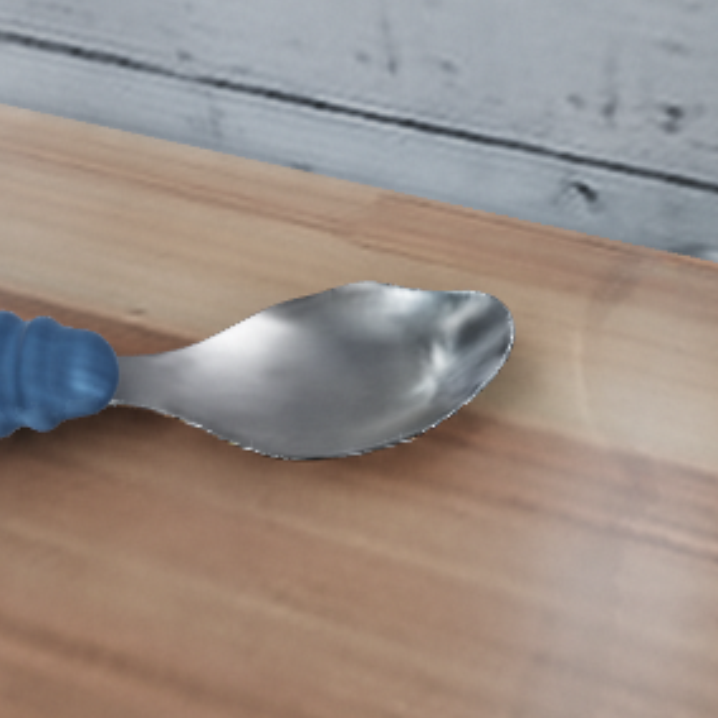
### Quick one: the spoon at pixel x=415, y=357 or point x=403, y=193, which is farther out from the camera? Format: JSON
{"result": "point x=403, y=193"}

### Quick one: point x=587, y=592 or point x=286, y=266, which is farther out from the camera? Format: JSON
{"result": "point x=286, y=266"}

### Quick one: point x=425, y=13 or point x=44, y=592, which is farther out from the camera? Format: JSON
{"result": "point x=425, y=13"}

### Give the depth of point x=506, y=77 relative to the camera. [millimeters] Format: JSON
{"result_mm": 116}

